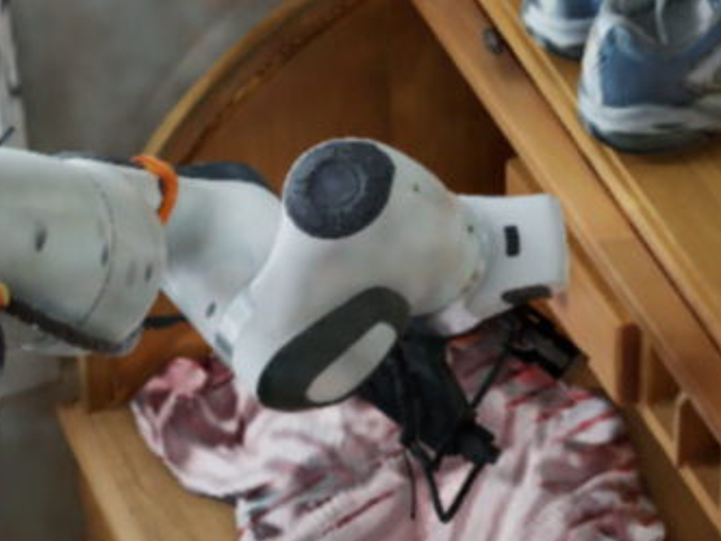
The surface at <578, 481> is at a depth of 2.57 meters.
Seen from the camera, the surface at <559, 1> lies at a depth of 2.32 meters.
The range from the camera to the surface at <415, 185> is 2.06 meters.
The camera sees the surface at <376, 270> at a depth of 2.06 meters.
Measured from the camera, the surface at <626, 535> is 2.54 meters away.
